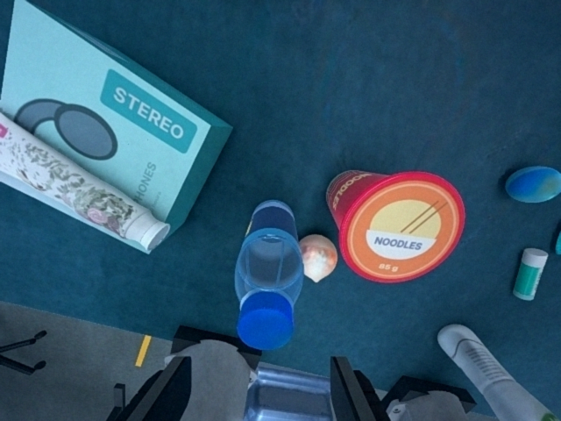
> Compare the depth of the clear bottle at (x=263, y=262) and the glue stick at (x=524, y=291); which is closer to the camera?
The clear bottle
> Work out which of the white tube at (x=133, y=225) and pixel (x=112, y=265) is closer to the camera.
The white tube at (x=133, y=225)
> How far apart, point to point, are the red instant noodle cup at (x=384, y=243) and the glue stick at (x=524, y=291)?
379 mm
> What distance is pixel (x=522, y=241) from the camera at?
324 mm
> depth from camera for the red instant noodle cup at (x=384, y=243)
178 mm
